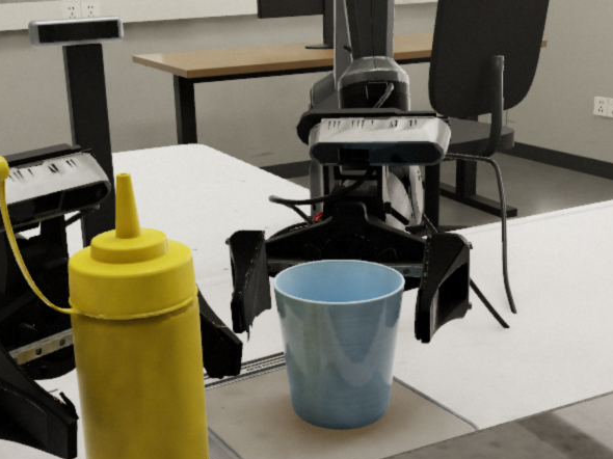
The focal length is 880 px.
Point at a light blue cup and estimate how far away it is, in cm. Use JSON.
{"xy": [338, 328], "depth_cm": 47.6}
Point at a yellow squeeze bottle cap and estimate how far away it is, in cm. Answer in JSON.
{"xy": [161, 278], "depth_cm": 40.0}
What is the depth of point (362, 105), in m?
0.689
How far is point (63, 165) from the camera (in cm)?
47.4
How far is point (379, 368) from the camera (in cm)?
49.4
